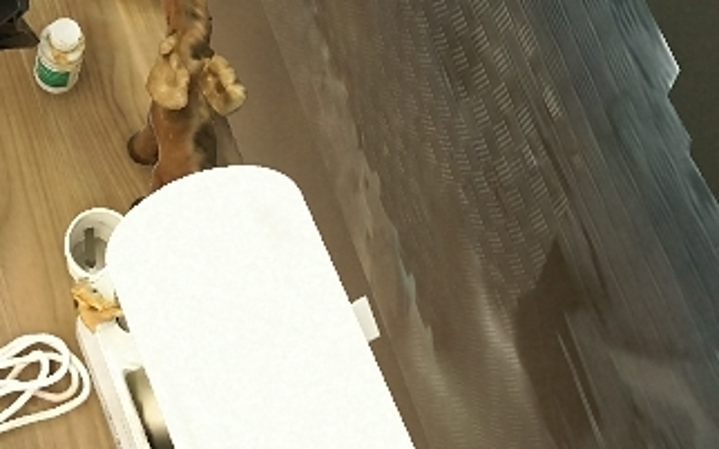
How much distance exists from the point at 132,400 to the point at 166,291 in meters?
0.172

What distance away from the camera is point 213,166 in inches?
38.17

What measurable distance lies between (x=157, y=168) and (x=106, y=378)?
7.27 inches

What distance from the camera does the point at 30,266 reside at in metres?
1.010

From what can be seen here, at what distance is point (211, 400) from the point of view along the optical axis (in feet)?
2.348

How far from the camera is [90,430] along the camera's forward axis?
3.246 ft

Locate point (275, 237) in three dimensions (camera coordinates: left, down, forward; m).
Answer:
(0.055, 0.009, 0.756)

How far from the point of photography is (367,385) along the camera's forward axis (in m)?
0.745

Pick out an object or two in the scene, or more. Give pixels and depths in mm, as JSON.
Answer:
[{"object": "white bottle", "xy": [61, 65], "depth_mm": 1000}, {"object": "brown toy moose", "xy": [184, 88], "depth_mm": 936}, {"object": "white indoor herb planter", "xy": [251, 362], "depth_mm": 729}]

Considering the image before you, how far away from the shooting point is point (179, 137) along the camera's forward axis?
96.4 centimetres

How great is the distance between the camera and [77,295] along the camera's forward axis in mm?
867

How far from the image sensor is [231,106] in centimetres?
94.7

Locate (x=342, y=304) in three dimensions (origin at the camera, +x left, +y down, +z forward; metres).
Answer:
(0.012, 0.051, 0.755)
